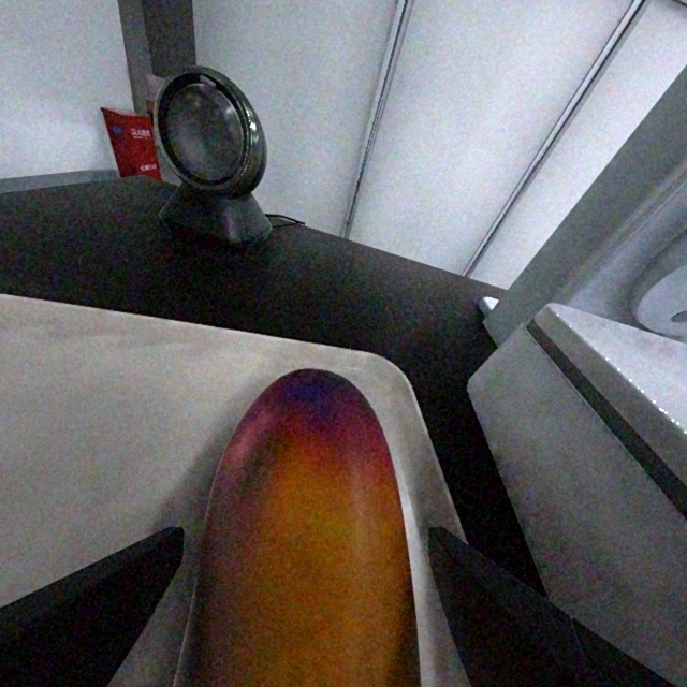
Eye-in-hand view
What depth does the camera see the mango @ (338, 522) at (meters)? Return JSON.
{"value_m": 0.060}

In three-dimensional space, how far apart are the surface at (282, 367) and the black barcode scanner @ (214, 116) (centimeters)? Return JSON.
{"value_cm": 23.3}

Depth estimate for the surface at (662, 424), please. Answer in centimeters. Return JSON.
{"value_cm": 7.9}

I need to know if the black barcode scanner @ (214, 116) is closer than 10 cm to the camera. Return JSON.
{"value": false}

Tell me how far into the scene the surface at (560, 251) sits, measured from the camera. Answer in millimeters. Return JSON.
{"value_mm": 231}

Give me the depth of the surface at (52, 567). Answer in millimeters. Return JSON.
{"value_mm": 80}

